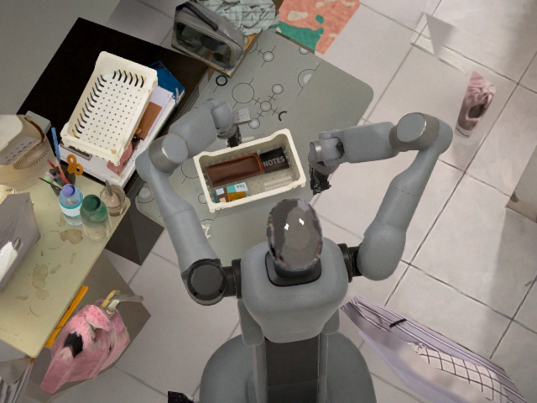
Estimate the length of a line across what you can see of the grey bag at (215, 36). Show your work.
Real span ≈ 26.4 cm
Endpoints: (174, 13), (245, 53)
Span in pixels = √((245 − 174)² + (53 − 13)²) = 81 px
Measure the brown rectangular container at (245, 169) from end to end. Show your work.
Real span ≈ 16.6 cm
Endpoints: (208, 177), (260, 162)
Span in pixels = √((260 − 208)² + (177 − 162)²) = 54 px
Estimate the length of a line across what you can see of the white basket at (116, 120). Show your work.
Real span ≈ 18.4 cm
Endpoints: (83, 92), (137, 119)
Span in pixels = √((137 − 83)² + (119 − 92)²) = 60 px
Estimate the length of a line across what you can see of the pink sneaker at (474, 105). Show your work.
Real span ≈ 9.4 cm
Endpoints: (462, 102), (487, 110)
Span in pixels = √((487 − 462)² + (110 − 102)²) = 26 px
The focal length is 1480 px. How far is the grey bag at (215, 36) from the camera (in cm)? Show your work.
Depth = focal length × real span ÷ span in pixels = 1480 × 26.4 ÷ 81 = 482.4 cm
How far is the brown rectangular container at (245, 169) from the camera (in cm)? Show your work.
Depth = focal length × real span ÷ span in pixels = 1480 × 16.6 ÷ 54 = 455.0 cm
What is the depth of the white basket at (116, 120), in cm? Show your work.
Depth = focal length × real span ÷ span in pixels = 1480 × 18.4 ÷ 60 = 453.9 cm
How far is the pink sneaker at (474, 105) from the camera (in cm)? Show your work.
Depth = focal length × real span ÷ span in pixels = 1480 × 9.4 ÷ 26 = 535.1 cm
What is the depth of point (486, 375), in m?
4.799
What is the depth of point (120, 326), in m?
4.598
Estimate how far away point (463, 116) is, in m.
5.293
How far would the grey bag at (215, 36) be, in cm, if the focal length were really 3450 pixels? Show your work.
Depth = focal length × real span ÷ span in pixels = 3450 × 26.4 ÷ 81 = 1124.4 cm
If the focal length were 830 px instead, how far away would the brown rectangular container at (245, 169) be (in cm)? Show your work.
Depth = focal length × real span ÷ span in pixels = 830 × 16.6 ÷ 54 = 255.1 cm
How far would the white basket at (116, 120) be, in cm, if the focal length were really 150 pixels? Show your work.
Depth = focal length × real span ÷ span in pixels = 150 × 18.4 ÷ 60 = 46.0 cm
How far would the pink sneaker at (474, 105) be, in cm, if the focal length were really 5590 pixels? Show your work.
Depth = focal length × real span ÷ span in pixels = 5590 × 9.4 ÷ 26 = 2021.0 cm
